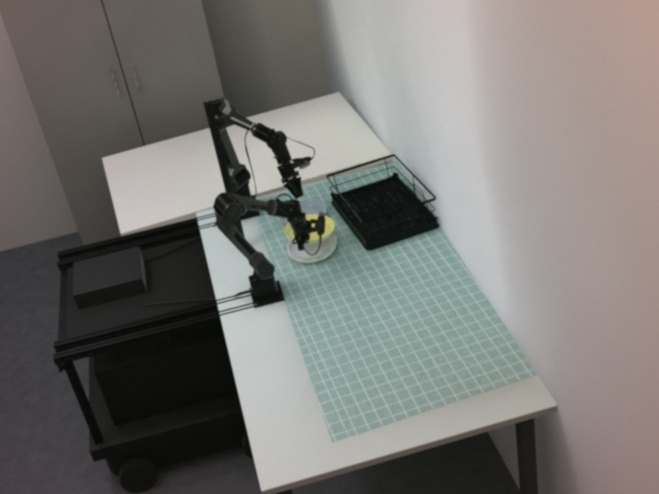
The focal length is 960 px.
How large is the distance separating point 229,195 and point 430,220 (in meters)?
0.823

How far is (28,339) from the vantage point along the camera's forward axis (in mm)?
4736

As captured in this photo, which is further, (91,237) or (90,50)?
(91,237)

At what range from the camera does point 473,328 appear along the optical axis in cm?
311.1

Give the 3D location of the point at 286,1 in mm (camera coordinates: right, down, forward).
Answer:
(-231, -1309, 5123)

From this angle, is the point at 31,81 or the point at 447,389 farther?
the point at 31,81

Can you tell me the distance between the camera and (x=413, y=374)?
2.974m

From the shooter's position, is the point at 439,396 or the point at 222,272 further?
the point at 222,272

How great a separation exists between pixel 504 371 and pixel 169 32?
2535 millimetres

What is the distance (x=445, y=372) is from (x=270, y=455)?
59.5 centimetres

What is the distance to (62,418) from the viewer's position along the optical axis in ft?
13.822

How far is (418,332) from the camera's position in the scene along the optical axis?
10.291 ft

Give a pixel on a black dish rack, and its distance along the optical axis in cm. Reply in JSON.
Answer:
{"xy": [345, 170], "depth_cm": 385.0}

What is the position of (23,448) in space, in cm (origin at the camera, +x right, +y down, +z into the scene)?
(-129.6, 85.5, 408.8)

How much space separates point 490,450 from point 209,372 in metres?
1.110

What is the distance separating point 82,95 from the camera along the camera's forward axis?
15.181ft

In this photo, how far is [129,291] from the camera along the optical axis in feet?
11.800

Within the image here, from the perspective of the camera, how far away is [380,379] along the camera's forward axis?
9.781 ft
